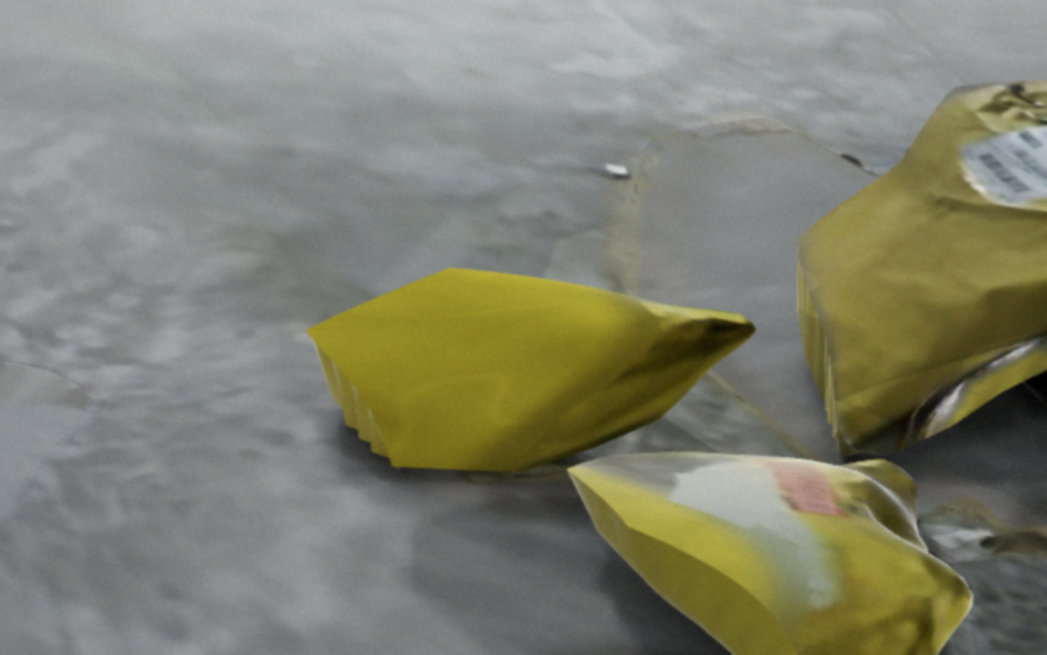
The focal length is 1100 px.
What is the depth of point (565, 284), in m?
0.792
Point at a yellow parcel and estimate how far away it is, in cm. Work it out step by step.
Location: (544, 392)
Opposite edges: (321, 365), (704, 375)
Apparent size = sqrt((704 - 321)^2 + (375 - 365)^2) = 383 px
True size: about 28.9 cm
Depth = focal length * true size / apparent size = 1100 * 28.9 / 383 = 83.0 cm
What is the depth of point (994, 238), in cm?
85.4
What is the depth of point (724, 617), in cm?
63.8
